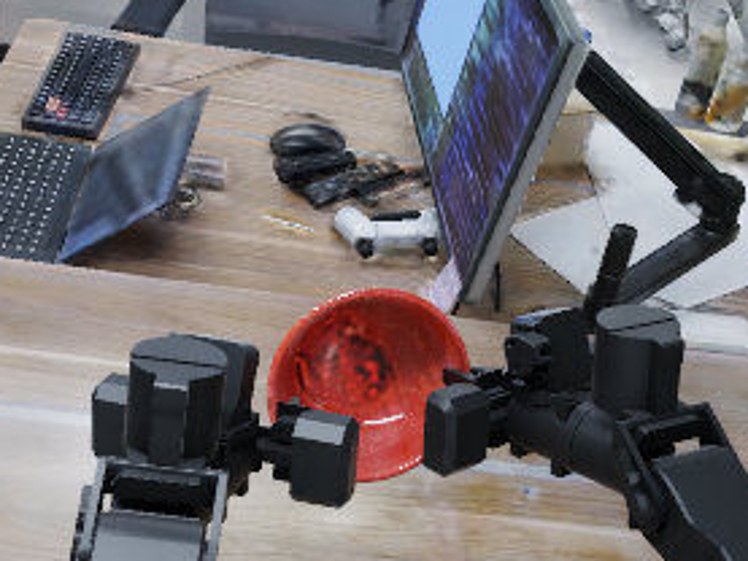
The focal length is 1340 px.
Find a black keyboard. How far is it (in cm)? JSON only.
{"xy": [90, 84], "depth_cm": 209.8}
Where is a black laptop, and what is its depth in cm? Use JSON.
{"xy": [31, 179], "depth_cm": 188.9}
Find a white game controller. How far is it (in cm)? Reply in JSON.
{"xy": [419, 235], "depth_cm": 189.9}
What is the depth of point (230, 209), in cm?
193.9
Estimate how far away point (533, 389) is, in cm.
96.7
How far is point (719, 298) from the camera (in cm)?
194.8
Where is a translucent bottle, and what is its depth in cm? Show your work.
Position in the image: (700, 82)
Edge pixels: (687, 118), (723, 9)
Apparent size = √((723 - 687)² + (118 - 9)²) = 115 px
Actual size ≈ 19.7 cm
Distance = focal length · actual size / apparent size = 1340 · 19.7 / 115 = 229.5 cm
